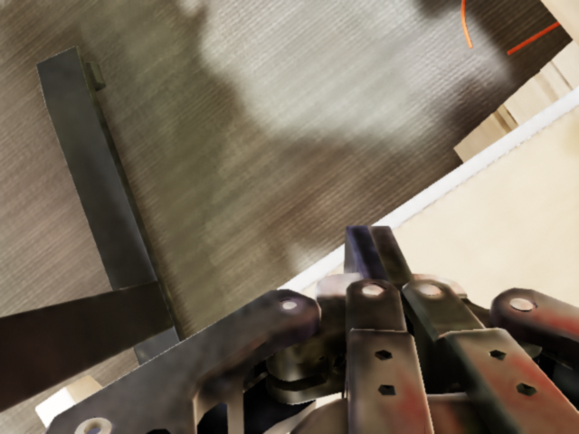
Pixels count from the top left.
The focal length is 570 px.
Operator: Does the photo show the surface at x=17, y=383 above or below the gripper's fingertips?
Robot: below
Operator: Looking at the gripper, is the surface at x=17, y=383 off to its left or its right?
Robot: left
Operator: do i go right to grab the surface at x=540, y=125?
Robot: yes
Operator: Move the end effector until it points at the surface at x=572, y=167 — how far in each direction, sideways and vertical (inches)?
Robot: 4.1 to the right and 0.0 up
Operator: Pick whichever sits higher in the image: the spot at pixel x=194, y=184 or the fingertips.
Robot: the spot at pixel x=194, y=184
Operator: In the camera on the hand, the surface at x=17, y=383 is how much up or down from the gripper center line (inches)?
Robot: 9.9 down
